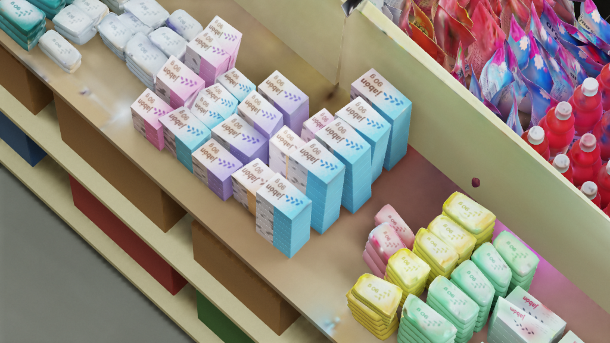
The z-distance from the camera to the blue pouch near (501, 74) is 4.6 metres.
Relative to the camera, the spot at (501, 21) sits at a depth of 4.7 metres.
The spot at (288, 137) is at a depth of 4.5 metres.
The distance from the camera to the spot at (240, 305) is 4.9 metres.
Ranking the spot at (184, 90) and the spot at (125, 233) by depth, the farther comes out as the spot at (125, 233).
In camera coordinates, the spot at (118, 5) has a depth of 4.7 metres.
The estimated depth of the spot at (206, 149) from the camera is 4.5 metres.
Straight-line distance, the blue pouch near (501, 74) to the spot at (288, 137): 0.5 metres.
